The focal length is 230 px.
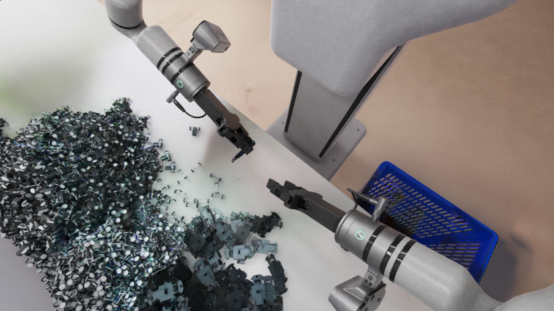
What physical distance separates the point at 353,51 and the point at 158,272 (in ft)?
1.772

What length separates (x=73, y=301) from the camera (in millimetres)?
407

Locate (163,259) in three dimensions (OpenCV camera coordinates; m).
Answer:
(-0.240, 0.221, 0.458)

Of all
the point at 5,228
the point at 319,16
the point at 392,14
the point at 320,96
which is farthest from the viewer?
the point at 320,96

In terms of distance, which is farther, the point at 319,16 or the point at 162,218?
the point at 162,218

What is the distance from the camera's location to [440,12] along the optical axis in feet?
0.872

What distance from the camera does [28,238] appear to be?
43.8 cm

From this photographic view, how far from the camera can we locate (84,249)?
0.421 m

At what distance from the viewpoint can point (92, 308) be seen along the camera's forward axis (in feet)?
1.326

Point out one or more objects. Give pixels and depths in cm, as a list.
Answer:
- blue plastic crate (481,236): 96.0 cm

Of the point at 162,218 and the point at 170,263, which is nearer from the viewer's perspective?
the point at 170,263

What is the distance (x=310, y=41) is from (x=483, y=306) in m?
0.395

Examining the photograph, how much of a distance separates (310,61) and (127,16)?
31.5 centimetres

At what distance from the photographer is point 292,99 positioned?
0.851m

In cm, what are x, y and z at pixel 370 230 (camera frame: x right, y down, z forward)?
(11.8, 9.5, 30.0)

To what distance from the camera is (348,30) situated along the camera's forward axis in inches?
12.75

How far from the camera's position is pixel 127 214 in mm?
492

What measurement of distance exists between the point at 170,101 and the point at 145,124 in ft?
0.806
